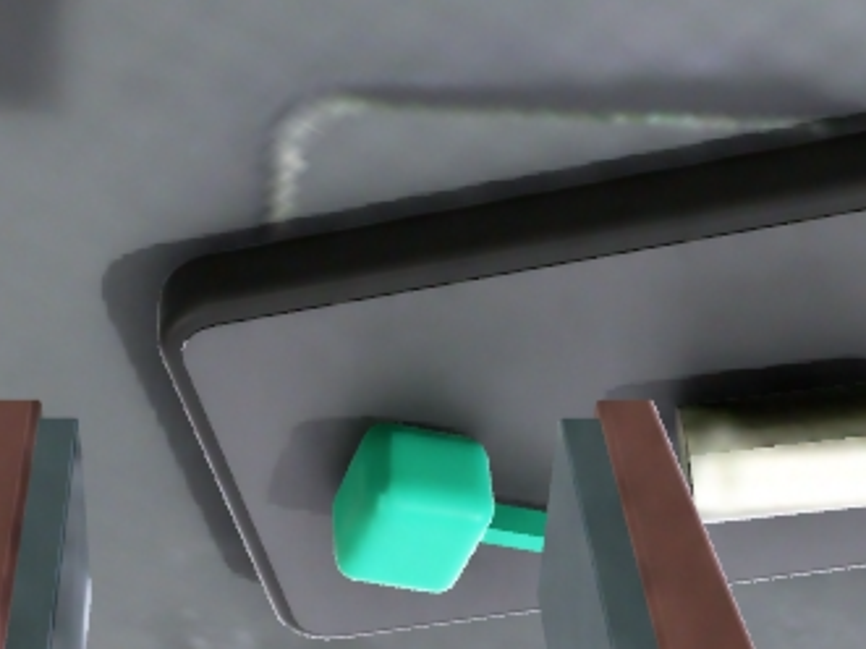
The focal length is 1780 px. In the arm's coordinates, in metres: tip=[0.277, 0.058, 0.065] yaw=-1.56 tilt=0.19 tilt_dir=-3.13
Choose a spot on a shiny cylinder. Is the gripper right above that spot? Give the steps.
Shiny cylinder: pixel (859, 420)
Spot straight below the gripper: (298, 15)
Offset right in the image ≈ 0.064 m
Offset up in the image ≈ -0.042 m
Image right, in the arm's axes = (cos(yaw), sin(yaw)) = (cos(-1.56), sin(-1.56)) = (0.011, -1.000)
Image up, in the arm's axes = (-sin(yaw), cos(yaw)) = (1.000, 0.011)
Move = offset right × image right + offset up × image up = 0.064 × (0.011, -1.000) + (-0.042) × (1.000, 0.011) = (-0.041, -0.064) m
Goal = tip + move = (0.277, 0.058) + (-0.041, -0.064) = (0.236, -0.006) m
Length of the move = √((-0.041)² + (-0.064)²) = 0.076 m
Lined up (within 0.02 m)? 0.076 ≥ 0.02, so no
